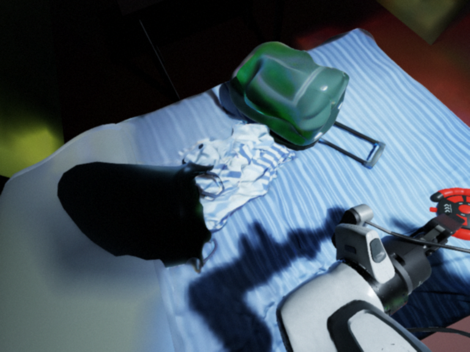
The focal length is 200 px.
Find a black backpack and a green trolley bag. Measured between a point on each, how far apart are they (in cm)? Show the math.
Black backpack: pixel (139, 206), depth ~ 62.2 cm
Green trolley bag: pixel (308, 90), depth ~ 65.4 cm
Gap in the image plane ~ 65.8 cm
Depth gap = 65.4 - 62.2 = 3.2 cm
Total distance = sqrt(gap in the image plane**2 + depth gap**2) = sqrt(65.8**2 + 3.2**2) = 65.9 cm
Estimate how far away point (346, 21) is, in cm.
164.0
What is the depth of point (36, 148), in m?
1.24
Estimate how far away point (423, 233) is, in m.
0.31
